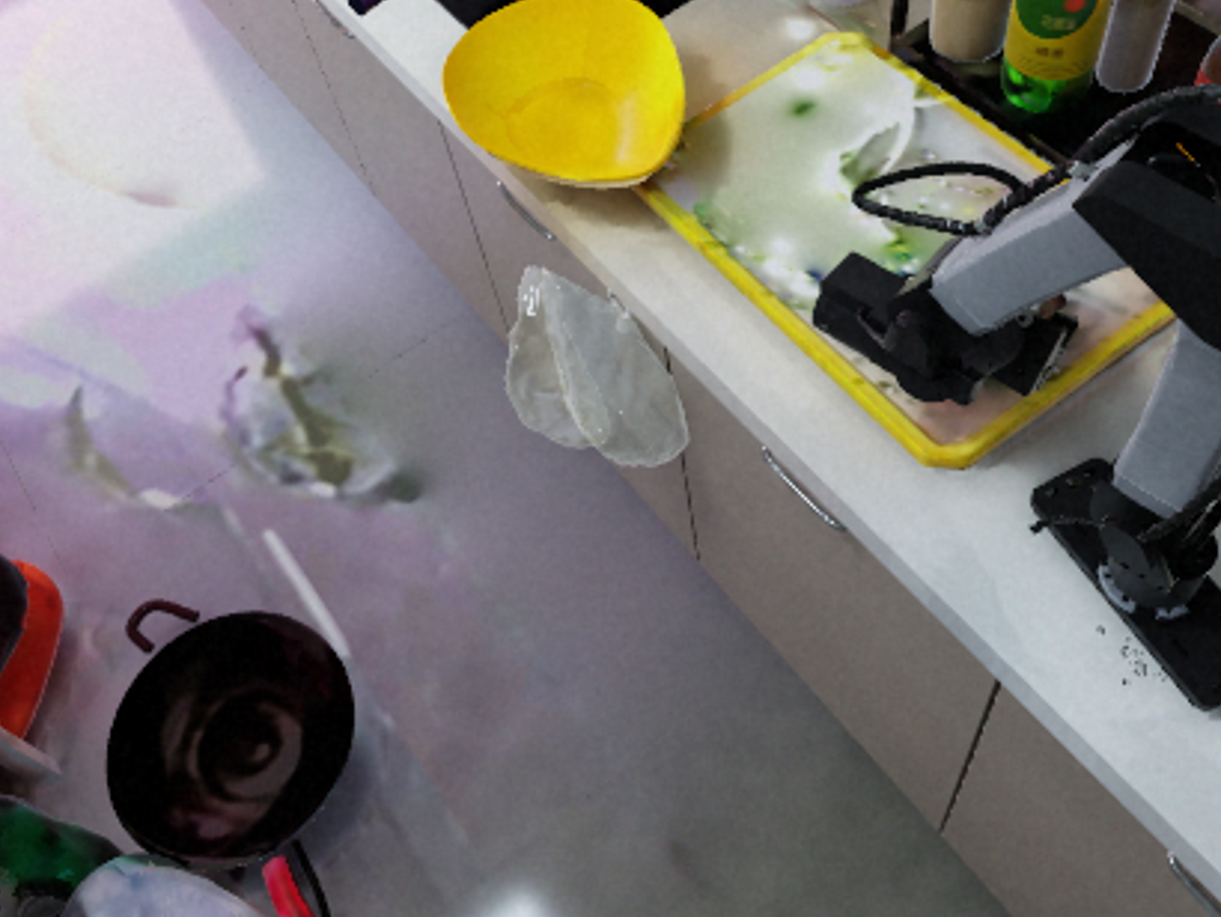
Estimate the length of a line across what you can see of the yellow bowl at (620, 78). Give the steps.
Physical size ≈ 24.4 cm
Edges: (443, 89), (684, 89)
Size in pixels = 684 - 443 = 241 px
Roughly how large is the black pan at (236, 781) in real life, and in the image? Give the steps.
Physical size ≈ 32.9 cm
Edges: (150, 661), (311, 821)
Size in pixels = √((311 - 150)² + (821 - 661)²) = 227 px
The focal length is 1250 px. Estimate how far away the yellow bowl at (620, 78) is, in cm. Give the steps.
Distance = focal length · physical size / size in pixels = 1250 · 24.4 / 241 = 126.6 cm
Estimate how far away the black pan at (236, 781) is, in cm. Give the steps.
Distance = focal length · physical size / size in pixels = 1250 · 32.9 / 227 = 181.2 cm
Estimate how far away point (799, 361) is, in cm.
111.3
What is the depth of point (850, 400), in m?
1.082
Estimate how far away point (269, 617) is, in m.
1.791
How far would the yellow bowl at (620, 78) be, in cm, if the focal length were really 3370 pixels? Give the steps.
Distance = focal length · physical size / size in pixels = 3370 · 24.4 / 241 = 341.2 cm
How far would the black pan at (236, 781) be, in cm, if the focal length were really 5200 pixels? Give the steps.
Distance = focal length · physical size / size in pixels = 5200 · 32.9 / 227 = 753.7 cm
